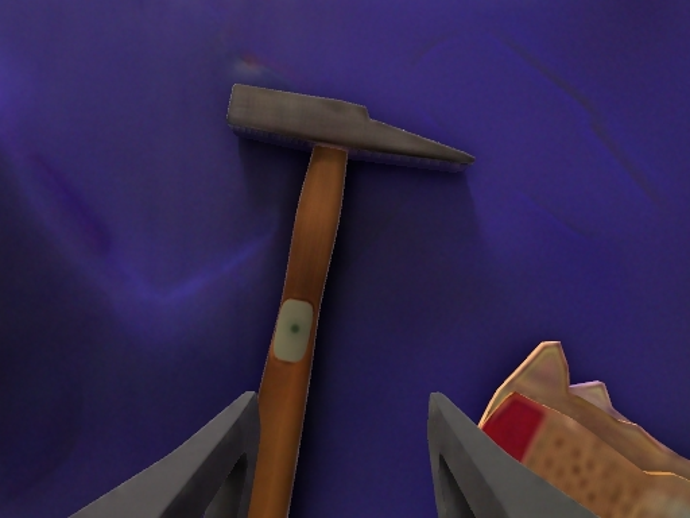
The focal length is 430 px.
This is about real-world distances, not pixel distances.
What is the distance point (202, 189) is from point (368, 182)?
3.37 inches

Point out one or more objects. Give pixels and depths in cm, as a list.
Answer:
- hammer [258, 107]: 20.1 cm

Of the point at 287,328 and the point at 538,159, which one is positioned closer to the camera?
the point at 287,328

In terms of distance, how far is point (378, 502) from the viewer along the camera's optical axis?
0.700 ft

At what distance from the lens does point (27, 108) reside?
0.721ft

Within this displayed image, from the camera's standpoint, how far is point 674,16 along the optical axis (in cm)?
22.9

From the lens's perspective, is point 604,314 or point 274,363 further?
point 604,314

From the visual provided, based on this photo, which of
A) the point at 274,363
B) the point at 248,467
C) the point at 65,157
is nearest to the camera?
the point at 248,467

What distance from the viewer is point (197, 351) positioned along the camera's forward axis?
0.706 feet

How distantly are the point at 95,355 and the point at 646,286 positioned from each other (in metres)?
0.28

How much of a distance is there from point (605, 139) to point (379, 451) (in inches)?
7.88

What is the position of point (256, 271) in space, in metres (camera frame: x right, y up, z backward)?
(-0.045, -0.007, -0.218)

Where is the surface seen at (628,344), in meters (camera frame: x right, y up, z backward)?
(0.146, -0.044, -0.220)

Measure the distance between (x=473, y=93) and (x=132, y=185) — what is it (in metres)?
0.18

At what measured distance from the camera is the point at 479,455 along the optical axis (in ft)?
0.25

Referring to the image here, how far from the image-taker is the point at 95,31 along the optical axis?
8.76 inches

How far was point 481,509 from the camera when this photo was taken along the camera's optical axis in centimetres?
7.1

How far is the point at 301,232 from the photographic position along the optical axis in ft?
0.67
